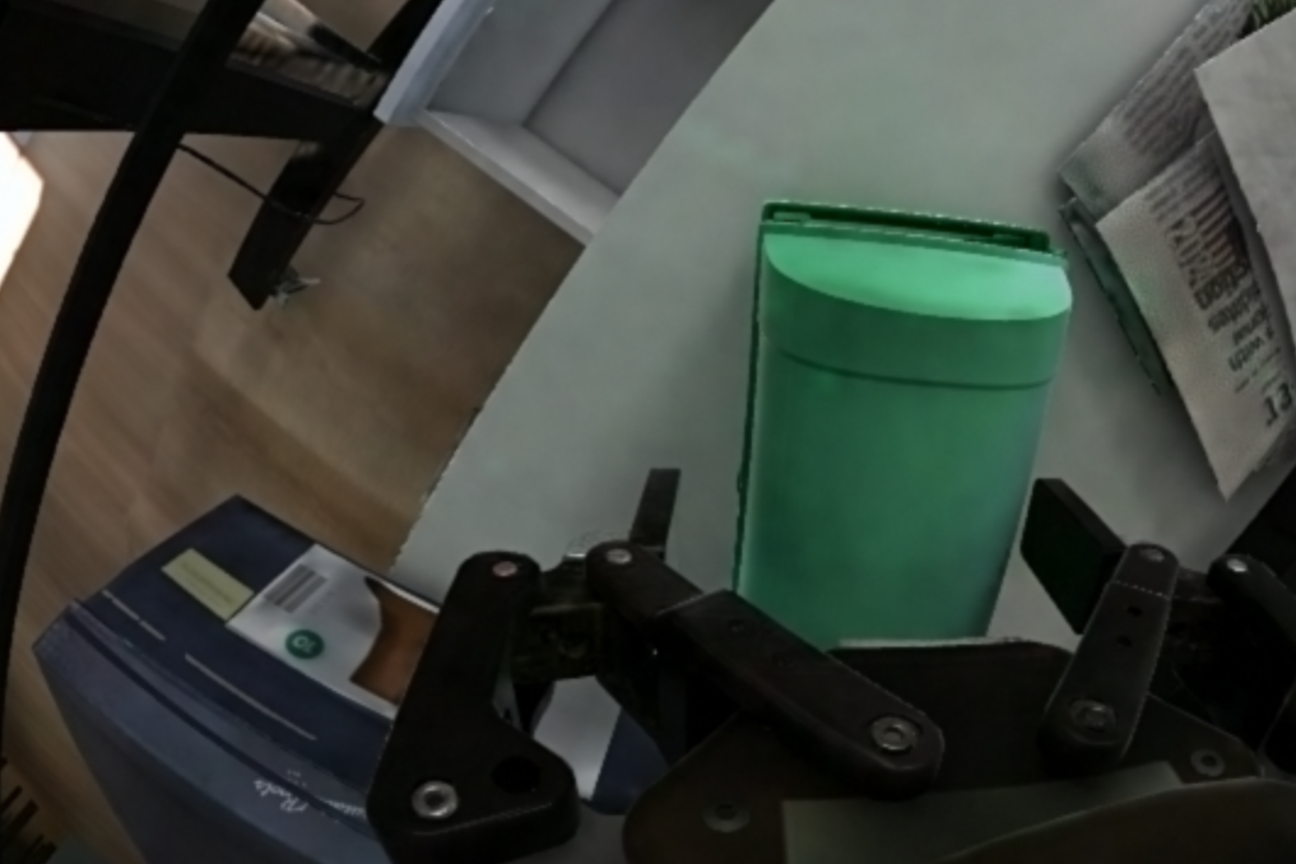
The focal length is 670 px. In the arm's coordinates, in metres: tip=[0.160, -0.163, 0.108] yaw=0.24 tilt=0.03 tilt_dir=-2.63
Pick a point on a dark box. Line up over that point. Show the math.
Dark box: at (325, 648)
Going straight down, the gripper lands at: (837, 431)
Gap right in the image ≈ -0.182 m
Gap up in the image ≈ -0.087 m
Image right, in the arm's axes = (cos(yaw), sin(yaw)) = (cos(0.24), sin(0.24)) = (0.971, 0.238)
Image up, in the arm's axes = (-sin(yaw), cos(yaw)) = (-0.238, 0.971)
Move = gap right × image right + gap up × image up = -0.182 × (0.971, 0.238) + (-0.087) × (-0.238, 0.971) = (-0.156, -0.128) m
Target = tip + move = (0.160, -0.163) + (-0.156, -0.128) = (0.004, -0.291) m
Length of the move = √((-0.156)² + (-0.128)²) = 0.202 m
Already lined up (within 0.02 m)? 0.202 ≥ 0.02, so no
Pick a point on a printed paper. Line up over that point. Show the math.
Printed paper: at (1128, 147)
Going straight down, the gripper lands at: (837, 431)
Gap right in the image ≈ 0.096 m
Gap up in the image ≈ 0.100 m
Image right, in the arm's axes = (cos(yaw), sin(yaw)) = (cos(0.24), sin(0.24)) = (0.971, 0.238)
Image up, in the arm's axes = (-sin(yaw), cos(yaw)) = (-0.238, 0.971)
Move = gap right × image right + gap up × image up = 0.096 × (0.971, 0.238) + 0.100 × (-0.238, 0.971) = (0.069, 0.120) m
Target = tip + move = (0.160, -0.163) + (0.069, 0.120) = (0.229, -0.043) m
Length of the move = √(0.069² + 0.120²) = 0.138 m
Already lined up (within 0.02 m)? 0.138 ≥ 0.02, so no
